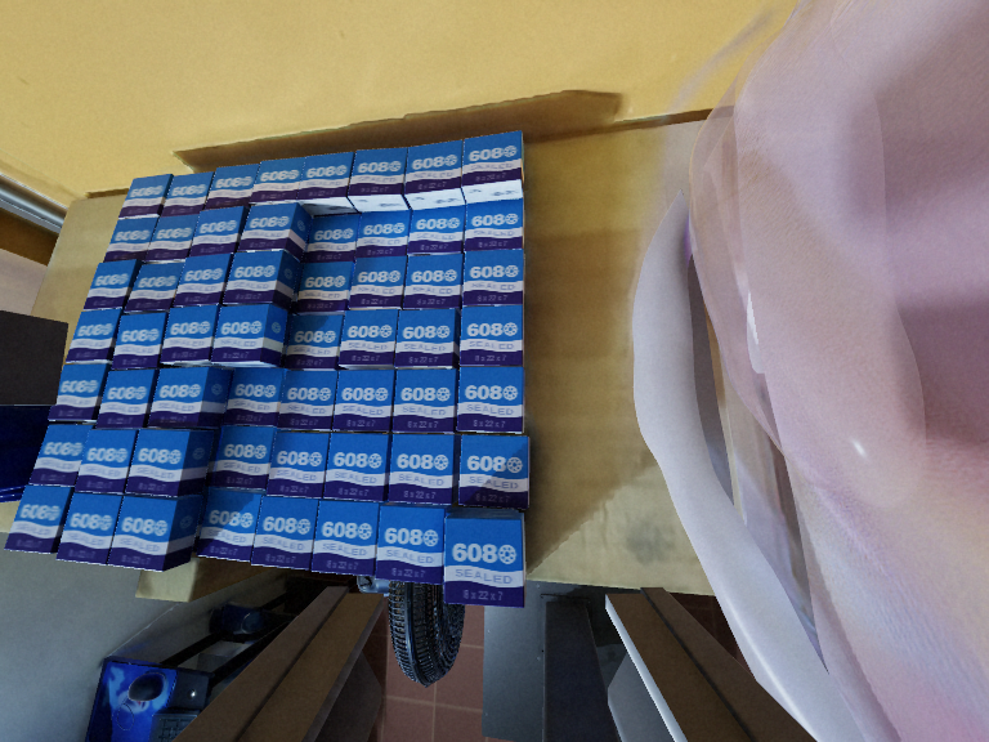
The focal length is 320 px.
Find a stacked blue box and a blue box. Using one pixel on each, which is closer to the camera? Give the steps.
Stacked blue box: pixel (166, 536), depth ≈ 16.9 cm
Blue box: pixel (482, 559), depth ≈ 14.3 cm
Comparison: 14.3 < 16.9
Answer: blue box
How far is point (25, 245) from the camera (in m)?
0.296
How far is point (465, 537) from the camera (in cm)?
14.6
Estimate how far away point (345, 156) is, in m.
0.210
